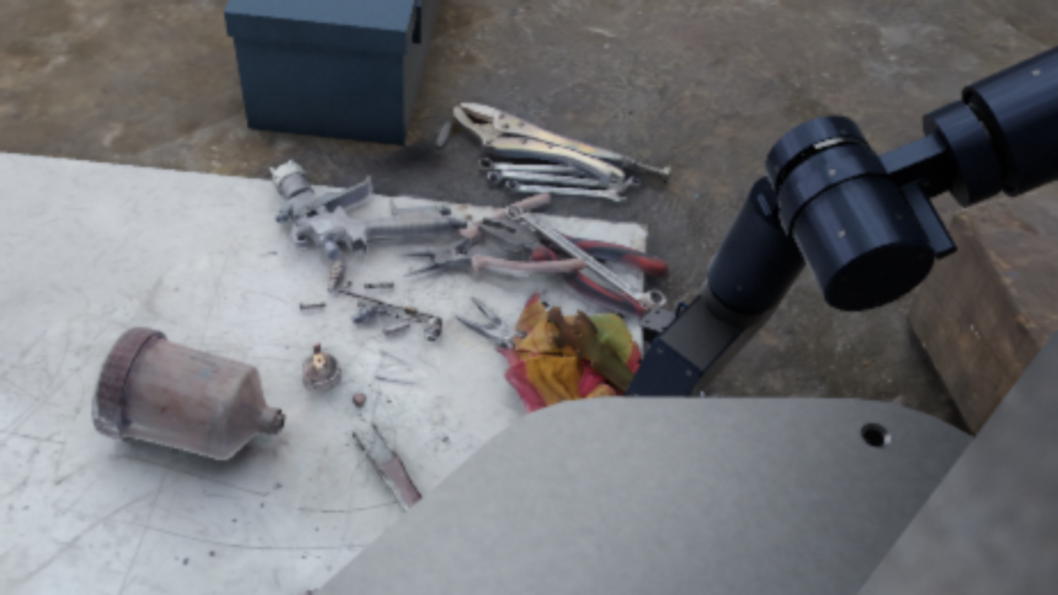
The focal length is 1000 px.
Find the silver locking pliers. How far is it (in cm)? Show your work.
Pixel: (509, 136)
Edges: (453, 118), (624, 175)
Apparent span = √((624 - 453)² + (175 - 118)²) = 180 px
Real span ≈ 20.8 cm
Distance from the camera = focal length · real span / apparent span = 1000 · 20.8 / 180 = 115.6 cm
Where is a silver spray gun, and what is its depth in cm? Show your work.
Pixel: (312, 213)
Edges: (274, 215), (467, 222)
Apparent span = √((467 - 274)² + (222 - 215)²) = 193 px
Real span ≈ 19.7 cm
Distance from the camera = focal length · real span / apparent span = 1000 · 19.7 / 193 = 102.1 cm
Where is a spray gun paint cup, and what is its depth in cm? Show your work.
Pixel: (186, 406)
Edges: (126, 382), (283, 427)
Apparent span = √((283 - 126)² + (427 - 382)²) = 163 px
Real span ≈ 13.0 cm
Distance from the camera = focal length · real span / apparent span = 1000 · 13.0 / 163 = 79.8 cm
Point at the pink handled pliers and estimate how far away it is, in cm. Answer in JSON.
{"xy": [447, 255], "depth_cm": 100.5}
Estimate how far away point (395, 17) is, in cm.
102.3
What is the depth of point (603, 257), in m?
1.016
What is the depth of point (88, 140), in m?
1.115
